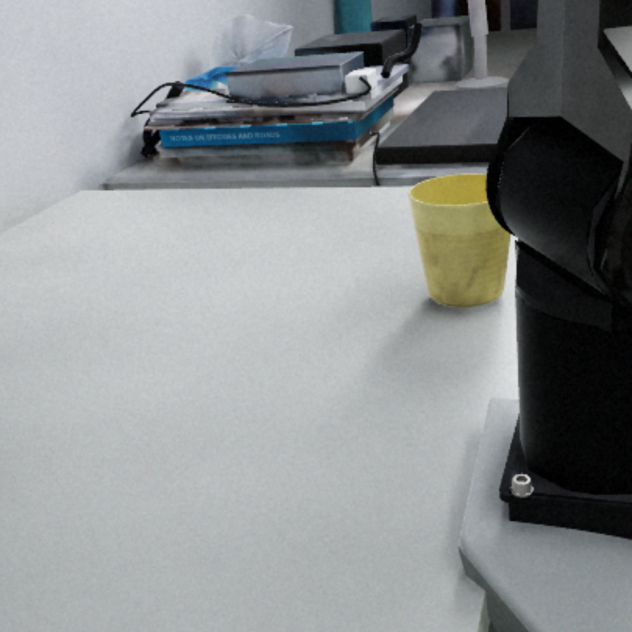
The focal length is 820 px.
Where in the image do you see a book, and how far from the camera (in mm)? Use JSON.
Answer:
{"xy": [269, 149], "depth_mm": 1049}

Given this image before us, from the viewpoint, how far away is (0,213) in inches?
36.11

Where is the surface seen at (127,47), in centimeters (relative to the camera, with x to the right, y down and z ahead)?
(-25.9, -36.8, 113.6)

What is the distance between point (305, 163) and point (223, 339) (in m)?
0.498

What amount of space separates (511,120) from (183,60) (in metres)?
1.030

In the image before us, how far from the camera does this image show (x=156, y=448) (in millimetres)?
478

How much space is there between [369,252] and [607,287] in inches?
17.58

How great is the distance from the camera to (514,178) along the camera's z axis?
1.075 feet

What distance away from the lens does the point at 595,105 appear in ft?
0.907

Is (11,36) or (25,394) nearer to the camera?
(25,394)

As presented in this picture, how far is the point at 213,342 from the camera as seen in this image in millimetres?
598

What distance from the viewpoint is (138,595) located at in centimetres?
37.0

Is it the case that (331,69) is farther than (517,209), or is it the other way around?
(331,69)

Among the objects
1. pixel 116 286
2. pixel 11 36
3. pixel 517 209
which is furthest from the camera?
pixel 11 36

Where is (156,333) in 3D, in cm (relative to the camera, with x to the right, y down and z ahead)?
(-12.1, 1.3, 62.5)

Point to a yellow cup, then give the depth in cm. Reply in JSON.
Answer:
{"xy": [451, 213], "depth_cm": 55.3}

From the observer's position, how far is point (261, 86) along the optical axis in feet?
3.336

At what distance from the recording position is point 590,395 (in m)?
0.319

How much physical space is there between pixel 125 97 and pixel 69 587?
880mm
